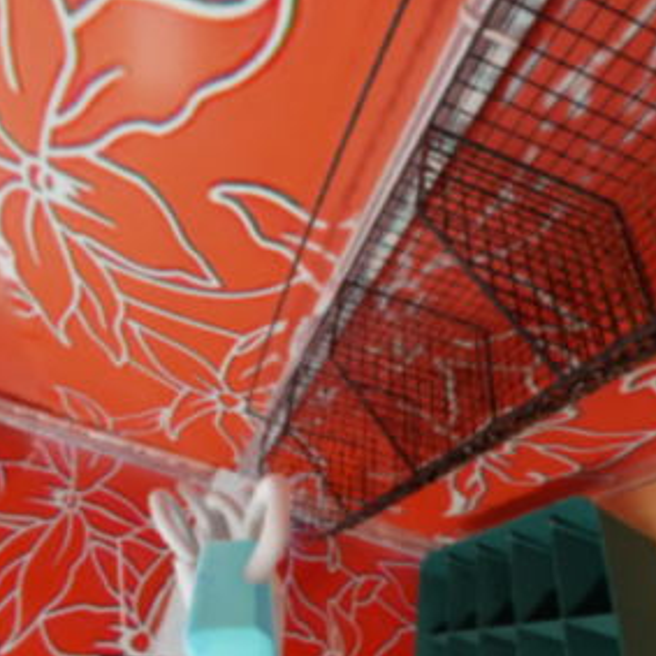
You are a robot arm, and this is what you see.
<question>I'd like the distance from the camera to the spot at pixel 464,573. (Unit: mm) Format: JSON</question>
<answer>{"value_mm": 552}</answer>
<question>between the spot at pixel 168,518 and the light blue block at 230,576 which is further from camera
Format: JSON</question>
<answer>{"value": "spot at pixel 168,518"}</answer>
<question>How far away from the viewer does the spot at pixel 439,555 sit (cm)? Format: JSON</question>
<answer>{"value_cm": 58.3}</answer>
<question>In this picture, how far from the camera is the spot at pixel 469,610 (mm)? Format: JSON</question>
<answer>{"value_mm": 514}</answer>
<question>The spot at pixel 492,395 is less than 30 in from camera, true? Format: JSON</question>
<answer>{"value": true}</answer>
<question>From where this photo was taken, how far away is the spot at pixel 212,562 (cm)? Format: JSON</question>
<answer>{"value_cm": 11.4}</answer>
